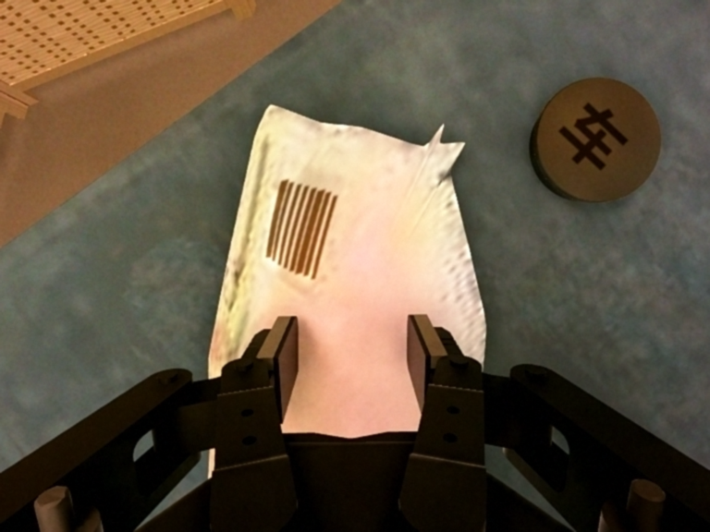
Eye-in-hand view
**Which gripper-frame move puts the fingers right at the spot at pixel (587, 91)?**
Approximately 9.9 centimetres to the right, 9.4 centimetres up and 4.6 centimetres forward.

**how far forward along the gripper's axis is the dark round disc at (607, 144) relative to the finger tips**
4.0 centimetres or so.

**As viewed from the wrist camera, by how much is the spot at pixel (362, 171) above or below the gripper's line?**
Shift 6.2 centimetres up to line up.

**State the gripper-frame displacement from the fingertips to the spot at pixel (242, 301).**
4.4 centimetres to the left, 1.2 centimetres up and 1.5 centimetres forward, relative to the hand.

**Gripper-to-dark round disc at (607, 144) alignment offset, please.**
Shift it 10.7 centimetres to the right and 7.2 centimetres up.

**What lateral offset do the fingertips have to make up to be aligned with the spot at pixel (362, 171)?**
My estimate is 0.4 centimetres to the right.

